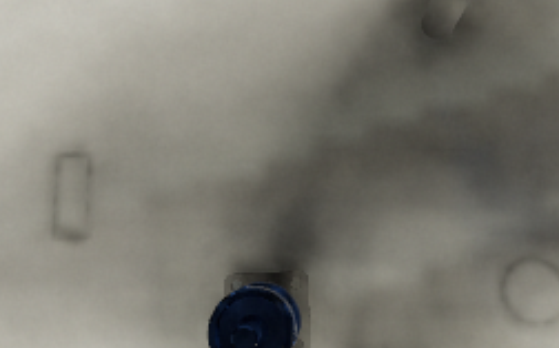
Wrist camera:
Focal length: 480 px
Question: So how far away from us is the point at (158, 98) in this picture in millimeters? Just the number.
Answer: 112

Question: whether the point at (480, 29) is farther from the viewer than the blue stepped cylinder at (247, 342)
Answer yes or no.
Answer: yes

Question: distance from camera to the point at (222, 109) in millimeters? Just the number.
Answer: 111

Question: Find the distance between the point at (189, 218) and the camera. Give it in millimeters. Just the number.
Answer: 106

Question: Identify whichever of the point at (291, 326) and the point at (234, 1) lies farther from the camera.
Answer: point at (234, 1)

